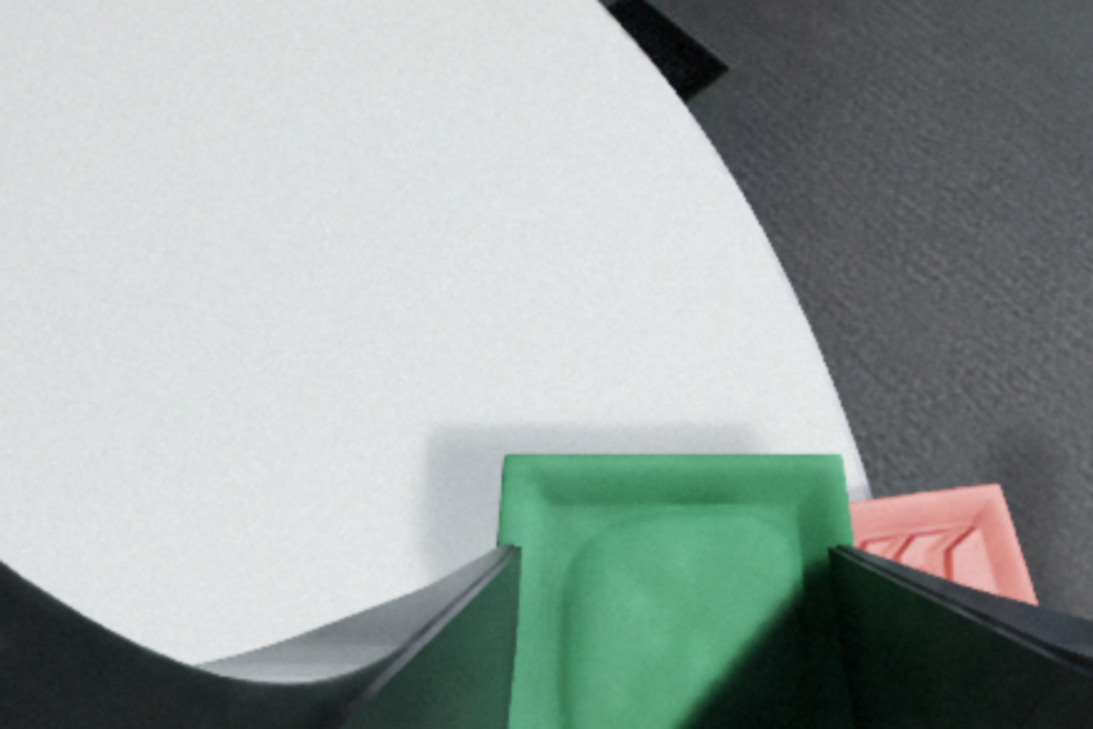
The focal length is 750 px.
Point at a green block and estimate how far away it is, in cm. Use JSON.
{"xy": [732, 705], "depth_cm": 10.5}
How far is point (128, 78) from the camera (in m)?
0.304
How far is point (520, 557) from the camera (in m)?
0.112
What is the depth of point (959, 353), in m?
1.027
